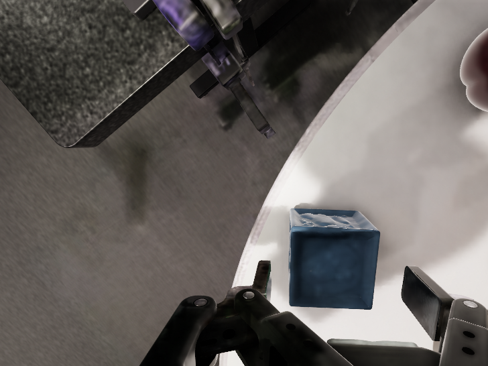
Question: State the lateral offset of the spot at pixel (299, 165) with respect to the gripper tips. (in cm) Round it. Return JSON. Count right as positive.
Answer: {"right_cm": -2}

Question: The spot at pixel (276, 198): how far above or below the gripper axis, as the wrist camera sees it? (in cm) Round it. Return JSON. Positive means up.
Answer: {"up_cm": 3}

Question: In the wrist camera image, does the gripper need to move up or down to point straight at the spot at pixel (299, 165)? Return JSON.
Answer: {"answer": "up"}

